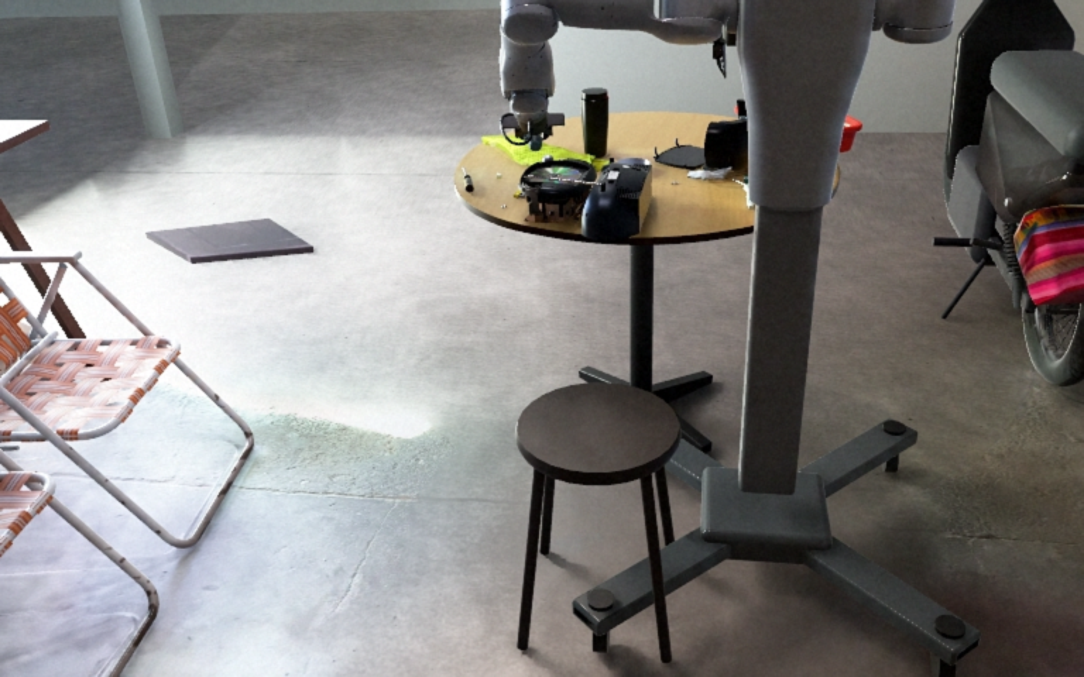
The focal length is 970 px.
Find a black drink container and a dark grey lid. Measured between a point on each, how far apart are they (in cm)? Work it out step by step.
Black drink container: pixel (594, 131), depth ≈ 247.2 cm
Dark grey lid: pixel (676, 154), depth ≈ 248.8 cm
Gap in the image plane ≈ 21.8 cm
Depth gap = 248.8 - 247.2 = 1.6 cm
Distance = sqrt(gap in the image plane^2 + depth gap^2) = sqrt(21.8^2 + 1.6^2) = 21.9 cm
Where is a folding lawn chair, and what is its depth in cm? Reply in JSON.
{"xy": [21, 380], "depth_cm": 244.5}
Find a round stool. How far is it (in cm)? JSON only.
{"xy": [600, 436], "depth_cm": 187.6}
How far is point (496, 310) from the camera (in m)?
3.423
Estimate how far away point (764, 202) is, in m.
1.802
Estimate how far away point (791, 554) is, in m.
2.091
